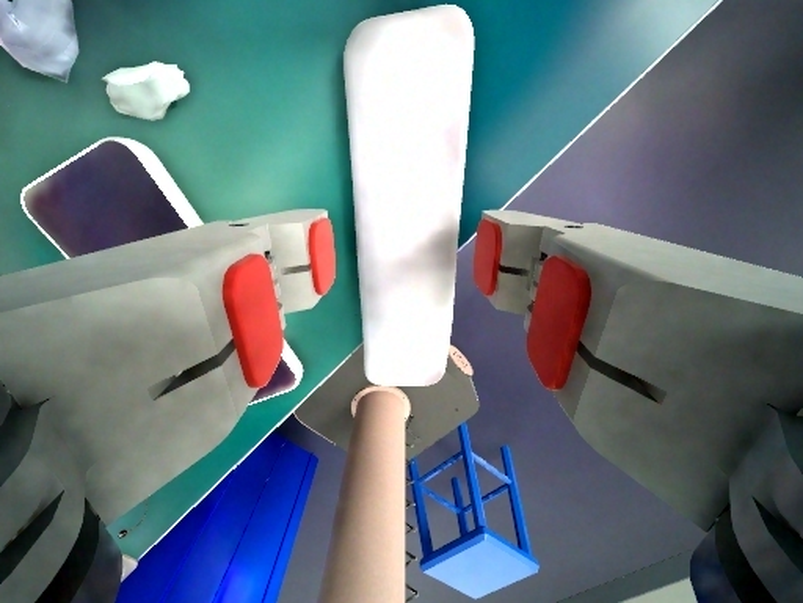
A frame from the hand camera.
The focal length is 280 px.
distance from camera to the small tissue scrap near (134,99):
5 inches
distance from camera to the white rounded bar near (410,244):
6 inches
width (the white rounded bar near (410,244)):
2 inches
